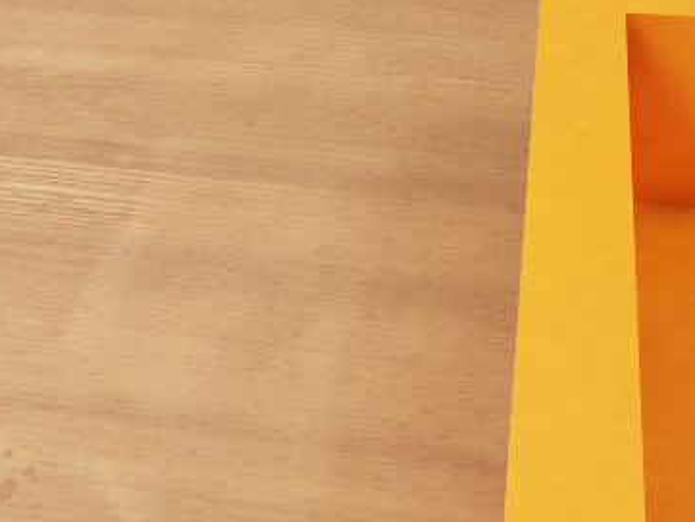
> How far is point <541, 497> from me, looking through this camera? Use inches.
roughly 7.7 inches
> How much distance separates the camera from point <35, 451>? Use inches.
roughly 11.5 inches
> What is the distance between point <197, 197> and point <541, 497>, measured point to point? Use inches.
roughly 7.7 inches
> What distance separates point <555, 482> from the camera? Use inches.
roughly 7.7 inches
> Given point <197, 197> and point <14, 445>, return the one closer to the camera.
point <14, 445>
